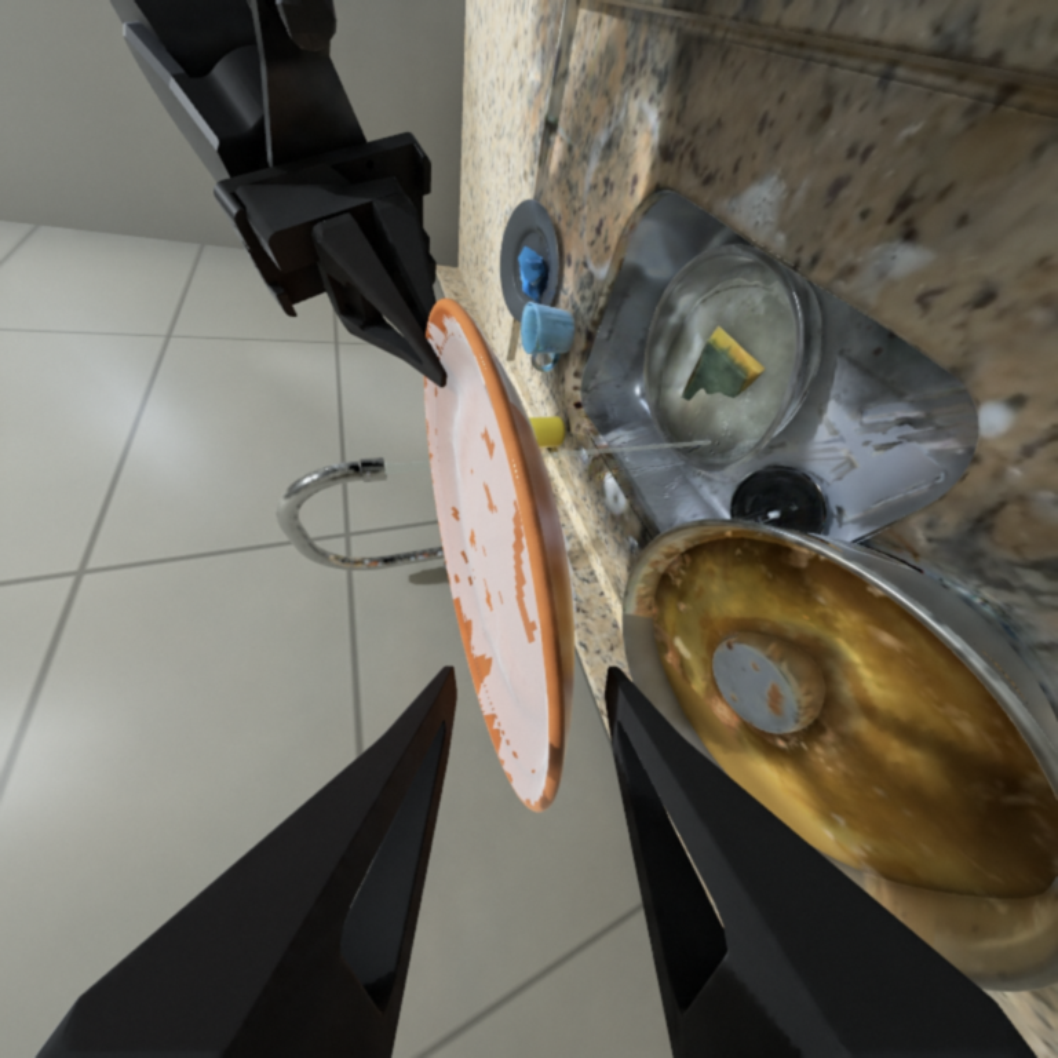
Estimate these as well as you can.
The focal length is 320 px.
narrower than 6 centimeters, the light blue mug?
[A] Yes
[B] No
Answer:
B
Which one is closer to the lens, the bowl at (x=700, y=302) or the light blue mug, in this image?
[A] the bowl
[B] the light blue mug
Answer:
A
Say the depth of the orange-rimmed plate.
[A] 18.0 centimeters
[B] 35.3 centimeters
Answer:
A
